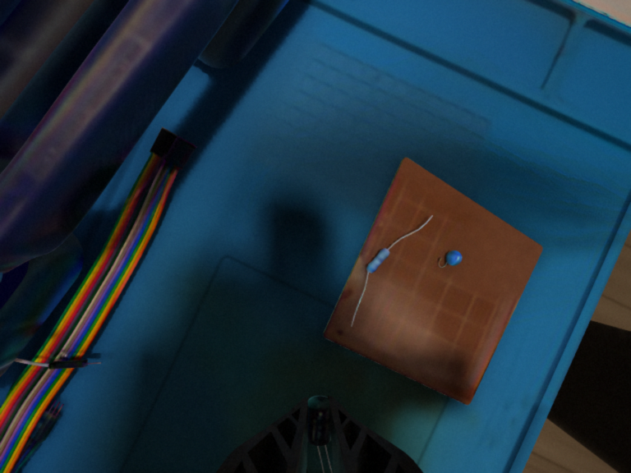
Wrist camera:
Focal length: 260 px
Need to know how much deeper the rainbow ribbon cable near x=97, y=282 is than the black capacitor near x=315, y=432. A rough figure will do.
1 inch
Estimate how far the dark wire connector near x=48, y=415 lies from point x=441, y=43 in the physical scene.
(a) 10 inches
(b) 5 inches
(a)
Please report the distance between the lens and point x=528, y=132. A rough figure will do.
5 inches
In this picture, how far from the camera is the dark wire connector near x=48, y=415?
(a) 5 inches
(b) 2 inches
(c) 1 inch
(d) 3 inches
(a)
Could you estimate how far point x=436, y=56 is from the camera?
(a) 8 inches
(b) 5 inches
(c) 3 inches
(b)
How far away does the blue resistor near x=380, y=256 sit from the point where this was shot? A rough figure will do.
4 inches
I need to know: is point x=574, y=51 over 2 inches from the camera?
(a) Yes
(b) No
(a)
